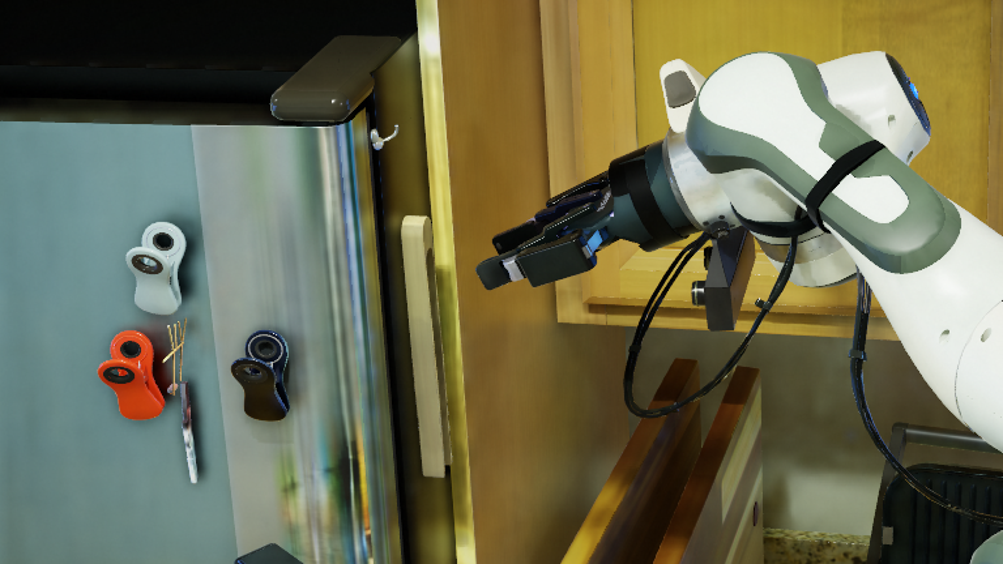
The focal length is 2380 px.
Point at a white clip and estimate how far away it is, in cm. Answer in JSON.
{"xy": [165, 264], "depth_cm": 173.5}
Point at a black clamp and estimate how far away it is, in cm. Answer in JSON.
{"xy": [263, 374], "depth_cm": 175.2}
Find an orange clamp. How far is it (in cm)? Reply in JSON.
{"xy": [141, 397], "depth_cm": 180.2}
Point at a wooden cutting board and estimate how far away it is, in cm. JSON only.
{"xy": [718, 535], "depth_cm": 229.9}
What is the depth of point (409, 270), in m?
1.847
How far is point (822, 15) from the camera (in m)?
2.066
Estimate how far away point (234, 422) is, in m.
1.818
